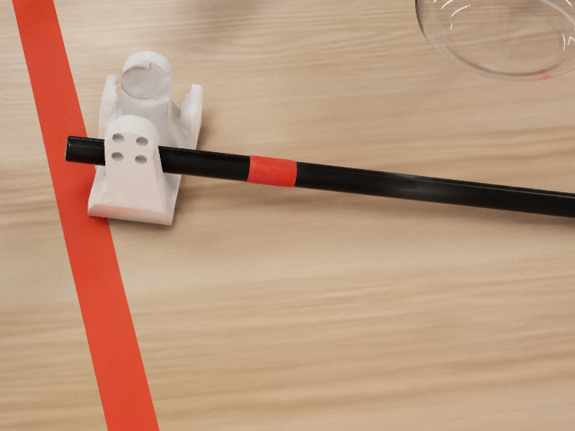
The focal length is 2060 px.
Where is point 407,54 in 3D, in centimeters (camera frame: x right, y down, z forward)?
(5.9, -7.9, 101.3)

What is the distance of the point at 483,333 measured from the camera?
868 mm

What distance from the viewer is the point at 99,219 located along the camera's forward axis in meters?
0.901

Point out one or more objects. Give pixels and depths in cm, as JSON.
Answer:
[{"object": "black rod", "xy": [277, 174], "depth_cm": 89.0}, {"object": "white rod holder", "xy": [148, 74], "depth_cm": 89.4}]

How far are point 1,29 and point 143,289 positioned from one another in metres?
0.193

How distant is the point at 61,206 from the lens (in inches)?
35.66

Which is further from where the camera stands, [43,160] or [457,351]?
[43,160]

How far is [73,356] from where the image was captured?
0.837 m

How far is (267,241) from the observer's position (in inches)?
35.44

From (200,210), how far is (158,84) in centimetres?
5.9

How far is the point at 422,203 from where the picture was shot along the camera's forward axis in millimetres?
929

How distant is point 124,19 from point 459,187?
0.208 metres

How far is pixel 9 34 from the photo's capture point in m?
0.996

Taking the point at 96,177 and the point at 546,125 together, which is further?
the point at 546,125

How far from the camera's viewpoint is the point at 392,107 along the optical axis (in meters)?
0.980

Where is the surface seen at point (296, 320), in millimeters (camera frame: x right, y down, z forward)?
(4, 44, 864)

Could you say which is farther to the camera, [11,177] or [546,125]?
[546,125]

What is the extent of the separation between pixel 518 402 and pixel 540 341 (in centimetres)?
3.8
